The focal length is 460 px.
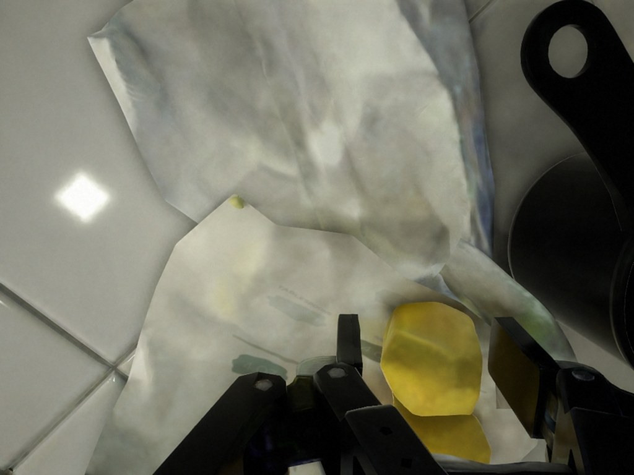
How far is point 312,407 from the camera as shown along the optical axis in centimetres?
11.4

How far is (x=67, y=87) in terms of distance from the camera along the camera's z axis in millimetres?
143

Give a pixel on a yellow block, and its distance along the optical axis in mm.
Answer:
[440, 355], 145 mm

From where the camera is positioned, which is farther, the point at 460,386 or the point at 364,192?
the point at 364,192

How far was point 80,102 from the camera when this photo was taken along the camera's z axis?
14.5cm

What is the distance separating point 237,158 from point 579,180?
0.389 ft

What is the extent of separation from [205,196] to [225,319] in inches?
1.82

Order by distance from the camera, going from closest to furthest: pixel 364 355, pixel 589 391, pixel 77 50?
pixel 589 391, pixel 77 50, pixel 364 355

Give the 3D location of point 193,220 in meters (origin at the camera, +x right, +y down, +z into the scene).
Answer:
(-0.043, -0.006, 0.162)

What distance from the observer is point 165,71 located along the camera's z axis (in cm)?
14.3

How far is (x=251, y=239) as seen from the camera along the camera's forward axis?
146 millimetres

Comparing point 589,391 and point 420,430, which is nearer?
point 589,391

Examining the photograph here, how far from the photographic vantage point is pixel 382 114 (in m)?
0.153

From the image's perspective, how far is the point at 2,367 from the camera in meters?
0.160

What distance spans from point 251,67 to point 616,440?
0.137m

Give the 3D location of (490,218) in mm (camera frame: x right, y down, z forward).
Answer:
(67, -8, 179)

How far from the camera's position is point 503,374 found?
0.495 feet

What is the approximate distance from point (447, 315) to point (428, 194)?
0.142 feet
